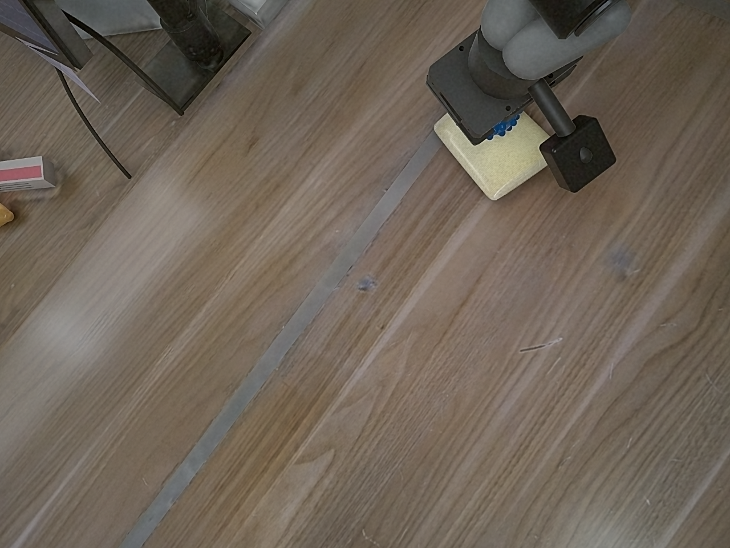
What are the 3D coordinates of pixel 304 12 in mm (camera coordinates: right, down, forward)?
(-70, -302, 745)

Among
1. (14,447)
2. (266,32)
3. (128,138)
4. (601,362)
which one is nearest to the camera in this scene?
(601,362)

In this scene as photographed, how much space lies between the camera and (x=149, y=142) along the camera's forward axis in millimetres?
790

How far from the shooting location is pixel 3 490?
65.3 cm

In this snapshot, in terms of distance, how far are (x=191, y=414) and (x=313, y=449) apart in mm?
131

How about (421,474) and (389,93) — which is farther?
(389,93)

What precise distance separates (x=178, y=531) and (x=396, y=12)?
58.0cm

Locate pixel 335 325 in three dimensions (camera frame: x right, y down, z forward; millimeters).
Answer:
(-29, 50, 622)

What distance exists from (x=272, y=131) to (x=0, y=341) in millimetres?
405

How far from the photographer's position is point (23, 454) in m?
0.660

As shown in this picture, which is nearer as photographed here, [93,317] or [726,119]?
[726,119]

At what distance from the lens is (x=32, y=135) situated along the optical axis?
83.9cm

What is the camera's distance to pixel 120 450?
636mm

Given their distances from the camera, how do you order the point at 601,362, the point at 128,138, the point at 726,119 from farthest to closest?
the point at 128,138 > the point at 726,119 > the point at 601,362

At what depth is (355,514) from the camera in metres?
0.566

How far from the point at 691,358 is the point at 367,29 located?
471mm

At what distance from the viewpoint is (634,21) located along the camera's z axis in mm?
643

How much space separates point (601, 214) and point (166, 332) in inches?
17.46

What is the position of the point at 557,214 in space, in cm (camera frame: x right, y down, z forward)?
(18.0, -5.5, 60.3)

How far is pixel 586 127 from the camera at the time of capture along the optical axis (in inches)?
18.19

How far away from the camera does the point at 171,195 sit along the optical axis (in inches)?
28.04

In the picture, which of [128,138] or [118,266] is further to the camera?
[128,138]

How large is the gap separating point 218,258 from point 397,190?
200 millimetres
